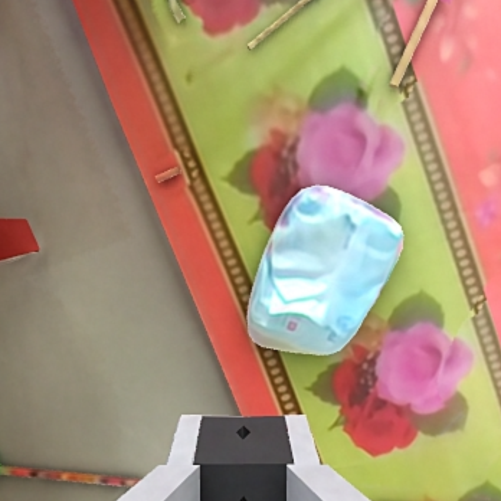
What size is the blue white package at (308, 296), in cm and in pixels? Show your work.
Real span ≈ 15.7 cm
Edges: (282, 351), (358, 198)
Apparent span = √((358 − 282)² + (351 − 198)²) = 171 px
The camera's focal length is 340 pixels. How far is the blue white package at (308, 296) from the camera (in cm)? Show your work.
Distance from the camera = focal length × real span ÷ apparent span = 340 × 15.7 ÷ 171 = 31.2 cm
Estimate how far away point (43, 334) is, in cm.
35.7
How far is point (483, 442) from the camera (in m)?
0.370
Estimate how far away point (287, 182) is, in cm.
33.9
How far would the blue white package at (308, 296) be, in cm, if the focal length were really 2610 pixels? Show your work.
Distance from the camera = focal length × real span ÷ apparent span = 2610 × 15.7 ÷ 171 = 239.6 cm
